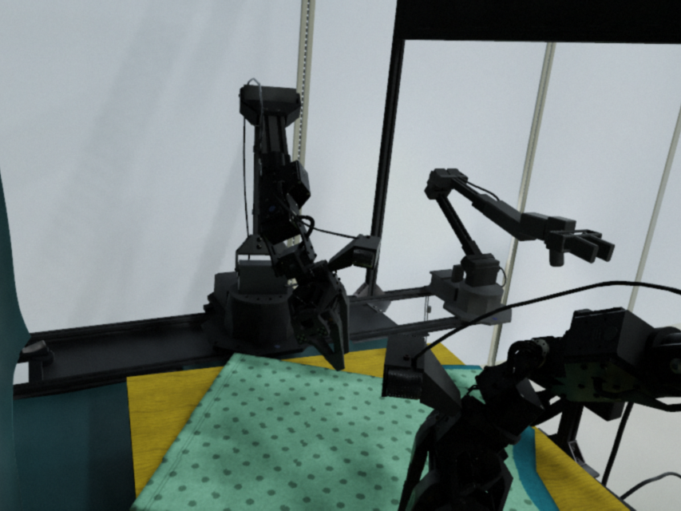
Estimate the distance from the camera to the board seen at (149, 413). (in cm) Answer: Its depth is about 72.5 centimeters.
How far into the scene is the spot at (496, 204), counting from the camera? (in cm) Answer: The camera is 126.3 centimeters from the spot at (496, 204).
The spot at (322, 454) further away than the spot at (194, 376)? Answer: no
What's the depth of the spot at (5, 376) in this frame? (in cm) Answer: About 89.0 centimeters from the camera.
